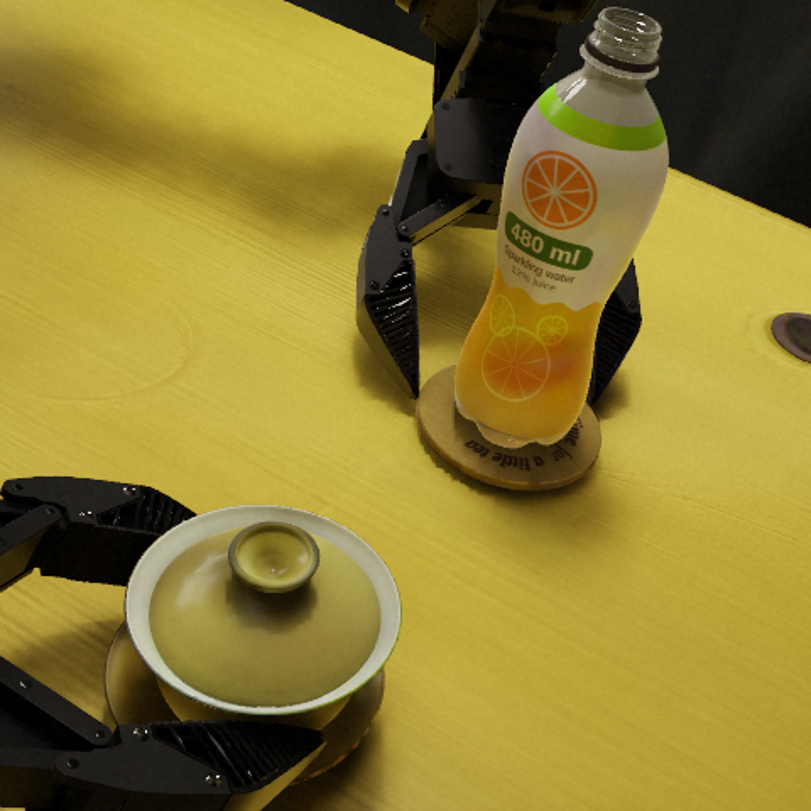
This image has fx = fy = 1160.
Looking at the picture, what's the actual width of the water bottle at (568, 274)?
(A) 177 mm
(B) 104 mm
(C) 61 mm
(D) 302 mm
(C)

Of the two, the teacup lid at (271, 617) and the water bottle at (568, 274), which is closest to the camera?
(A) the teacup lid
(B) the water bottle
(A)

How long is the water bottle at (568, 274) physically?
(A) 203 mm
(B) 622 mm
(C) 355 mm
(A)

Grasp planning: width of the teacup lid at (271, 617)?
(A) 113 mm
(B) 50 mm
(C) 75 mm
(C)

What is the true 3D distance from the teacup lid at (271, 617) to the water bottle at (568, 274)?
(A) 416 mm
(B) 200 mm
(B)

